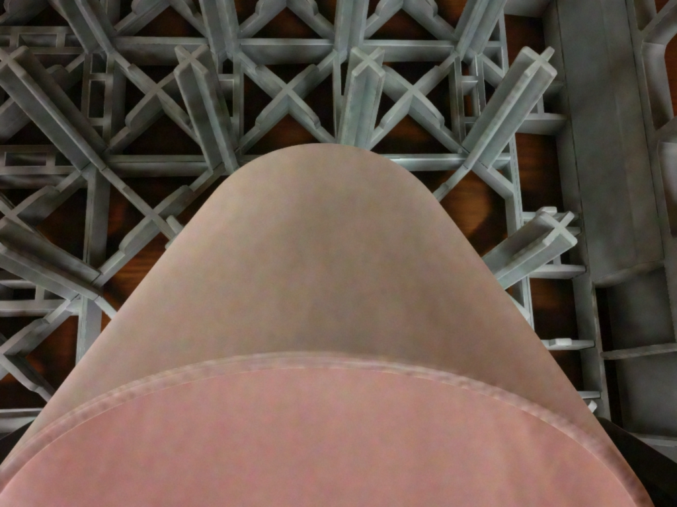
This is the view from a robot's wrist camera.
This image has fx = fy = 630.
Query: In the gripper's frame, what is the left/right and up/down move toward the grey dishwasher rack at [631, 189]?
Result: 10.9 cm right; 1.4 cm down
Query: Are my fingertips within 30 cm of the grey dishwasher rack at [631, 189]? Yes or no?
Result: yes
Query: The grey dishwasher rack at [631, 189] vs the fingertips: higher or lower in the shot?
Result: higher
